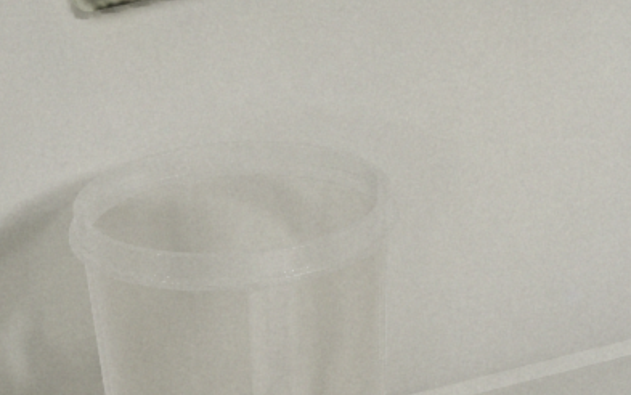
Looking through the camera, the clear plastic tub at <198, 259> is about 37 inches away.
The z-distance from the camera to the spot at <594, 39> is 44 inches.
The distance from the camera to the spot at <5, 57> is 40 inches.
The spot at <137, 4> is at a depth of 41 inches.
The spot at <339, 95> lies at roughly 43 inches from the camera.
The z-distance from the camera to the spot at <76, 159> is 41 inches.
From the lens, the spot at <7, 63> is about 40 inches away.
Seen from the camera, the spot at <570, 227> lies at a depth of 45 inches.
